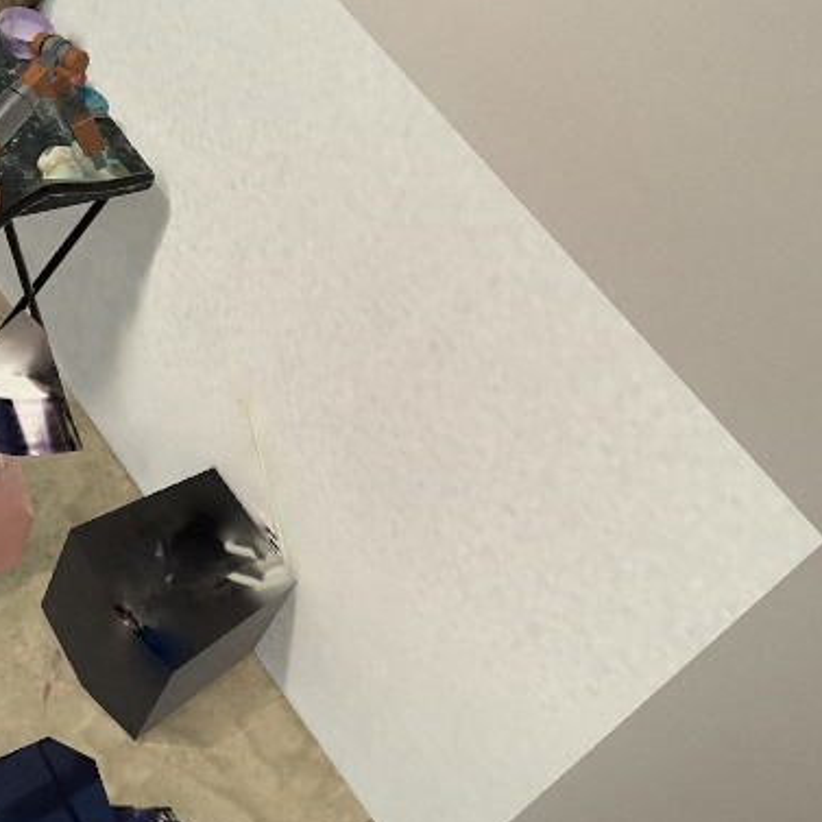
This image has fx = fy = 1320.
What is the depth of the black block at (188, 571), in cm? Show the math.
Actual span ≈ 48.8 cm
Edge pixels: (67, 660), (254, 523)
Span in the image = √((254 - 67)² + (660 - 523)²) = 232 px
Depth = focal length · actual span / span in the image = 1320 · 48.8 / 232 = 277.7 cm
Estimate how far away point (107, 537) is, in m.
2.702
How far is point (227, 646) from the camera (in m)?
2.776
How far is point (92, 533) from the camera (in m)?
2.694
